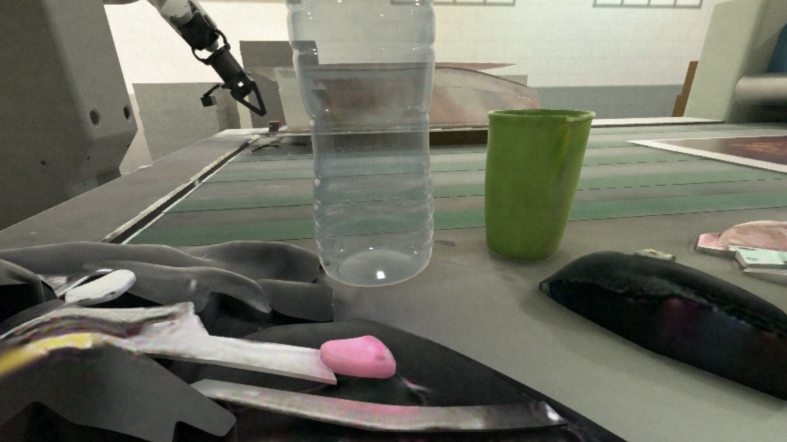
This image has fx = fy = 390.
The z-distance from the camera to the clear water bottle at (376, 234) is 23.7 cm.
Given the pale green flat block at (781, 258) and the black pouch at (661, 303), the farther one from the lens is the pale green flat block.
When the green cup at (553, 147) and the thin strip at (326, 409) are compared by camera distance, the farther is the green cup.
